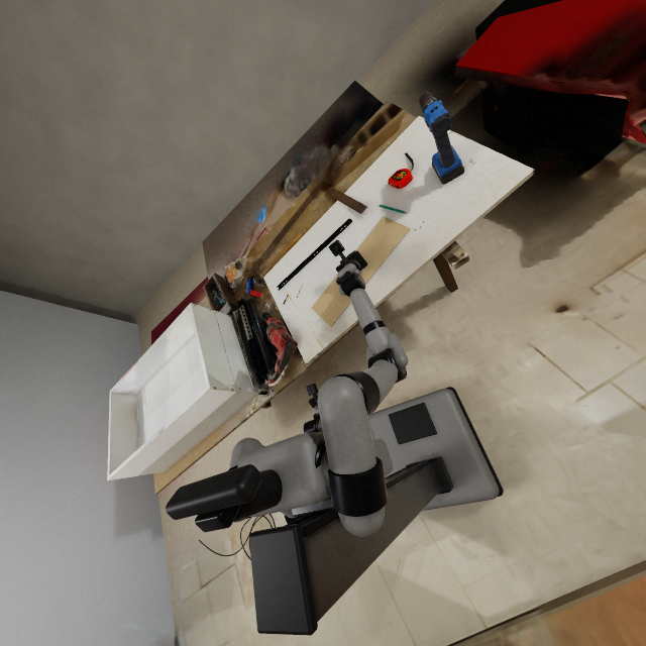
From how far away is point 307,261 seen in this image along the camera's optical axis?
1193 mm

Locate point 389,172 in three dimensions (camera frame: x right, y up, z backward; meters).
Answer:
(0.266, 0.608, -1.081)

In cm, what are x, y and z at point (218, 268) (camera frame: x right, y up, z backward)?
(-78.4, 40.5, -201.5)

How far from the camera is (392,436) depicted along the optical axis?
4.490 feet

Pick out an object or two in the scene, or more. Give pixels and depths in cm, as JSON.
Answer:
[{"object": "white drawer", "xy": [246, 394], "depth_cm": 112.7}, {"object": "large white panel", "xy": [437, 230], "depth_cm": 89.6}, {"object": "black drawer slide", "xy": [310, 257], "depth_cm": 119.1}, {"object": "white open box", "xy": [147, 409], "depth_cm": 139.3}]

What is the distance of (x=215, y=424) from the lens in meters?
1.217

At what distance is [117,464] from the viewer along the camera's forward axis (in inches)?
48.56

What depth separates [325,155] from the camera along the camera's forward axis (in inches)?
66.28

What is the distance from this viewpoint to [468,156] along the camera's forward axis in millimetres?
908

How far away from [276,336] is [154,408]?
79.6 centimetres

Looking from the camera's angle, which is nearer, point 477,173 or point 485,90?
point 477,173

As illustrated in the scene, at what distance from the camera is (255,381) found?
1137 millimetres

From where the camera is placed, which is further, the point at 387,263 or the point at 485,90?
the point at 485,90

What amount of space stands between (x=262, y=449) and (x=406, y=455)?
1.014m

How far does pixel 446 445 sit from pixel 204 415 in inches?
42.27

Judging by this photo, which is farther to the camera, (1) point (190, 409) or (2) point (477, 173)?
(1) point (190, 409)

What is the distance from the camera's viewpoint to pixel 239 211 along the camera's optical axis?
2079mm

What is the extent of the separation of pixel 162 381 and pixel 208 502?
122.7 centimetres
